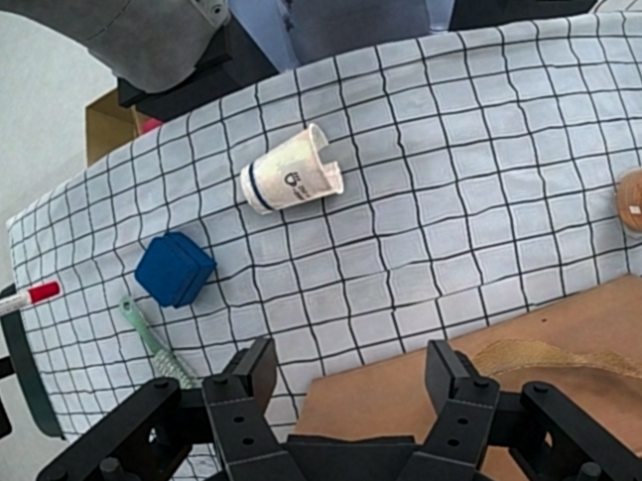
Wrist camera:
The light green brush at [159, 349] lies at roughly 43.0 cm from the camera.
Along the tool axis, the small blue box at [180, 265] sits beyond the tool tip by 21.6 cm.
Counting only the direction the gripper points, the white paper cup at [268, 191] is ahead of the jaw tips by 21.3 cm.
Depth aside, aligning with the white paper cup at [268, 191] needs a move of 8.0 cm to the left and 7.3 cm up.
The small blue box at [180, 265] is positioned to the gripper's left.
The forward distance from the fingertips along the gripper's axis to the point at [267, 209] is 23.0 cm.
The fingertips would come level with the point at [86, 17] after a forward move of 12.4 cm.
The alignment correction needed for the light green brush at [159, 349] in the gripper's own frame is 25.3 cm to the left and 11.9 cm down.
